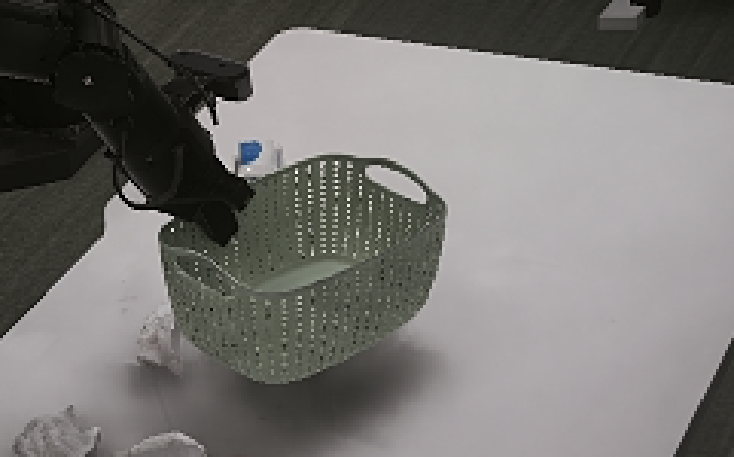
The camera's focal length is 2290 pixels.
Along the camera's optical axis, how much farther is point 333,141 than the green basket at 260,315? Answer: 0.5 m.
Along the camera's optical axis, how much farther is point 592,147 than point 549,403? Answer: 0.3 m.
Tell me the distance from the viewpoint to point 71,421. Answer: 1.8 m.
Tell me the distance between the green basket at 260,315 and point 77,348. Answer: 0.3 m.
